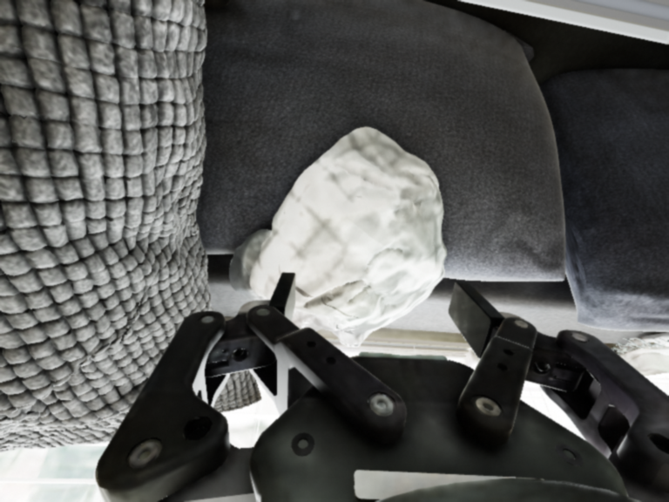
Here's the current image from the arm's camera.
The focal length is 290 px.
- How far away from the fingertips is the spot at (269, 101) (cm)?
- I'd put it at 22.3 centimetres.
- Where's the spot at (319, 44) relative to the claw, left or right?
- Going by the photo, left.
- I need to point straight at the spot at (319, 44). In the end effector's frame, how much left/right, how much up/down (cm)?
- Move the gripper 3.5 centimetres to the left and 17.7 centimetres up.
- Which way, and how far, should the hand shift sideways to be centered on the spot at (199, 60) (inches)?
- 4.4 inches to the left, more or less.
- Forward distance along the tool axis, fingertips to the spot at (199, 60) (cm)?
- 7.3 centimetres.
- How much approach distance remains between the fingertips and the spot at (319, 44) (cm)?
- Still 21.5 centimetres.
